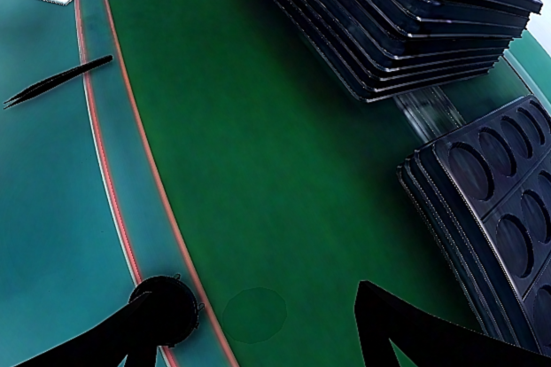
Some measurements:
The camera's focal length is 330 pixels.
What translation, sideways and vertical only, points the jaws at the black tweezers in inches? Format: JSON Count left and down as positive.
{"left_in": 6.9, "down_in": -2.9}
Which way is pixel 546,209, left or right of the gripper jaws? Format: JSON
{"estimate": "right"}
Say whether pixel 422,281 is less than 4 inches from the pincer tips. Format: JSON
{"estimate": false}
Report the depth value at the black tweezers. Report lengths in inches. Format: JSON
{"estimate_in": 10.2}
